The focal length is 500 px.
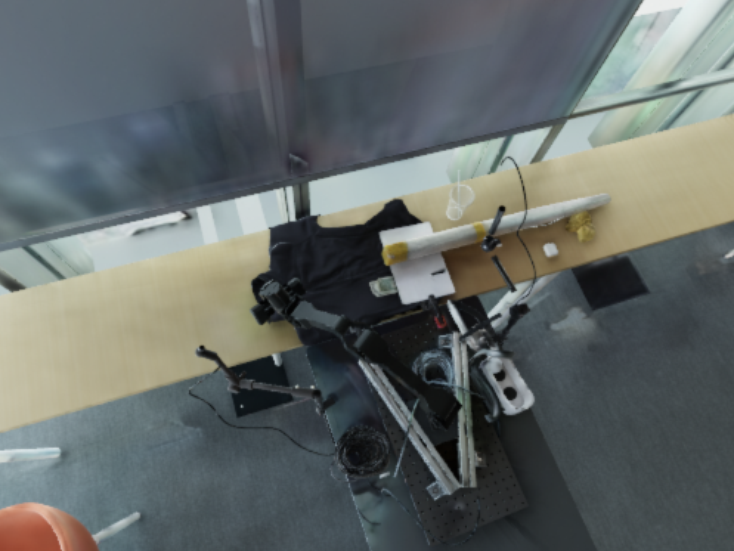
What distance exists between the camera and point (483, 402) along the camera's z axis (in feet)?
5.022

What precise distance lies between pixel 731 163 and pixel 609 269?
0.736m

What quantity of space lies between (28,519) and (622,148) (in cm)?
262.5

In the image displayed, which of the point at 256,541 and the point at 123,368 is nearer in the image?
the point at 123,368

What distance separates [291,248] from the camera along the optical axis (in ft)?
5.913

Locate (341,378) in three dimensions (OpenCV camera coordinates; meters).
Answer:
(-0.078, 0.318, 1.525)

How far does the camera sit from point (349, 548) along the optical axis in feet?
6.758

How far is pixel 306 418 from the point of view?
2.266m

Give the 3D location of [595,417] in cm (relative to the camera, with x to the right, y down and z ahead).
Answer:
(108.0, 67.3, 237.9)

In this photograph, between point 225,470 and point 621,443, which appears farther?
point 621,443

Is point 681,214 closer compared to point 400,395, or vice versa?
point 400,395

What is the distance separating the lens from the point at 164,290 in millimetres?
1734

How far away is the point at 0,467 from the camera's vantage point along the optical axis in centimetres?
207.6

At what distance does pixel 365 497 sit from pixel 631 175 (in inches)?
64.90

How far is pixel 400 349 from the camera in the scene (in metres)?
1.566

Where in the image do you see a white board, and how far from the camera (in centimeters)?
[417,271], 181.5 centimeters

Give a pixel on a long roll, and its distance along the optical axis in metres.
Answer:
(433, 244), 1.802 metres

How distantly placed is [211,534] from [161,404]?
60.8 cm

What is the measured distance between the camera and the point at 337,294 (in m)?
1.758
